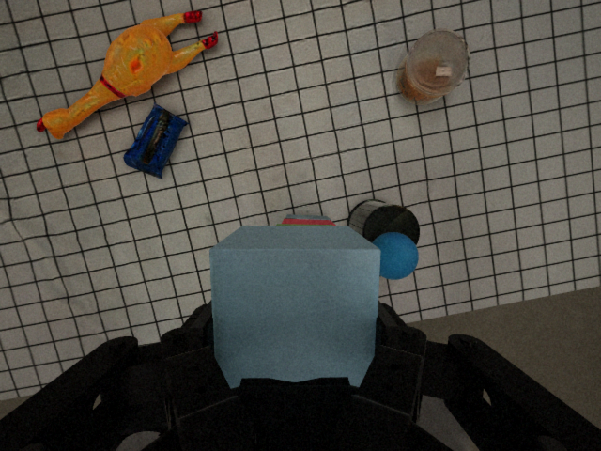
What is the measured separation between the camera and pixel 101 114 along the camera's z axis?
0.461 m

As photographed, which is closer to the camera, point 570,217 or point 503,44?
point 503,44

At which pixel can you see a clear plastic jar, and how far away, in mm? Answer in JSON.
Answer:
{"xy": [408, 91], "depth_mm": 434}

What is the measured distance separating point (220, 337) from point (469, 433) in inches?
3.68

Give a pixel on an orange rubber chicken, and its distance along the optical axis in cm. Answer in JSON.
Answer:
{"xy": [138, 45], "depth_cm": 38.1}

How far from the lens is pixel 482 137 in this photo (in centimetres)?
47.1

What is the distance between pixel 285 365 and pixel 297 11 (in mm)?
522

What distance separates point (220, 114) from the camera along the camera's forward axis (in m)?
0.461

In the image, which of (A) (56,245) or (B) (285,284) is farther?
(A) (56,245)

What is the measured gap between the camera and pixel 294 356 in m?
0.118

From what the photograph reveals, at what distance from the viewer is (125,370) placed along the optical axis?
3.50 inches

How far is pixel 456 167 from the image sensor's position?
476 mm

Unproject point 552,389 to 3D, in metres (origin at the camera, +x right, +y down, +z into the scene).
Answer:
(1.224, 0.795, 1.328)

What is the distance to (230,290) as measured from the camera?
0.113 m

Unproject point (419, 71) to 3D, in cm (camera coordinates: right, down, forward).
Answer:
(17.3, -22.4, 39.9)

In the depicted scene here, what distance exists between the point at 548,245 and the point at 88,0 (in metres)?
0.886

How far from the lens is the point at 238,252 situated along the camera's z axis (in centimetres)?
11.1

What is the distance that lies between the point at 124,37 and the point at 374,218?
0.436 metres
